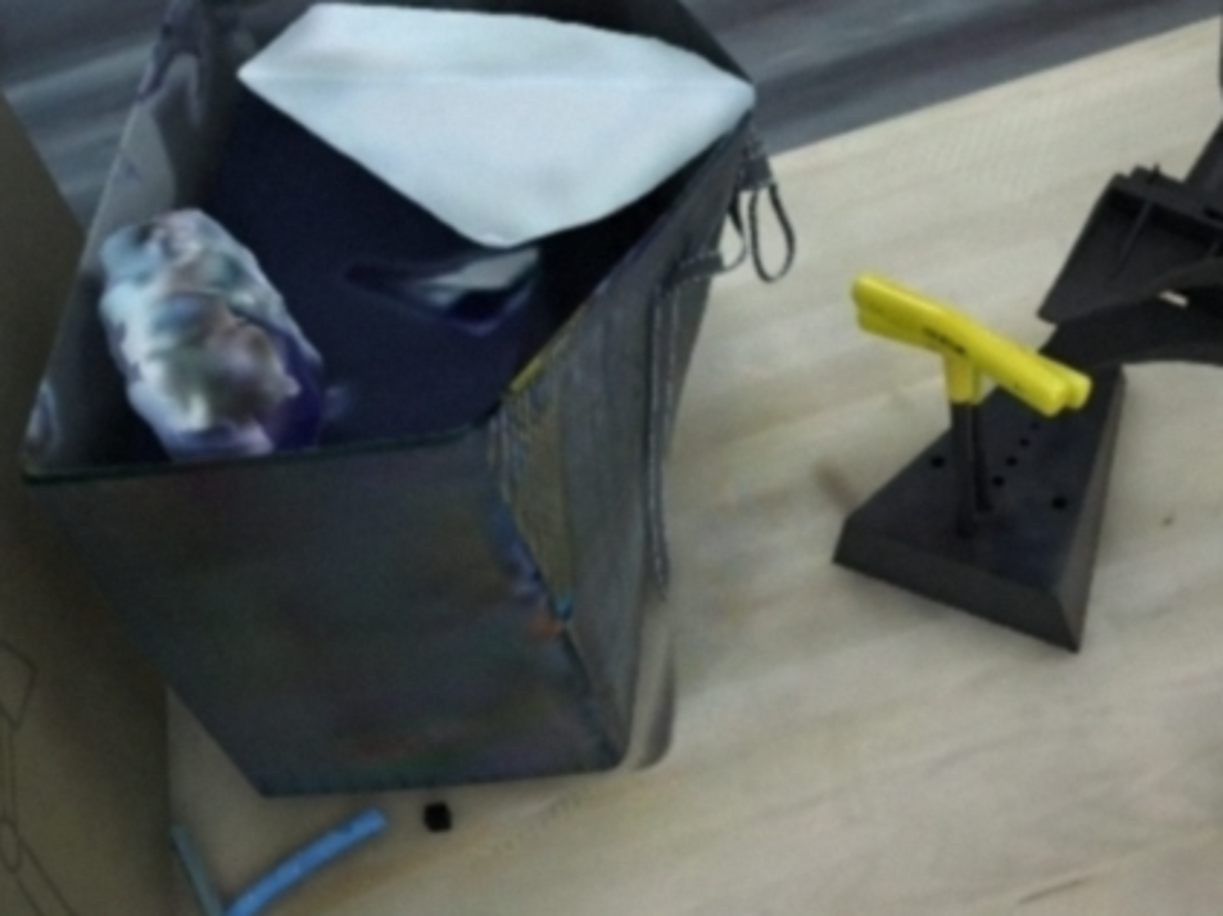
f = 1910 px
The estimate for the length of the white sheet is 223 mm.
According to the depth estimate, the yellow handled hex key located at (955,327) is 938 mm from the camera.
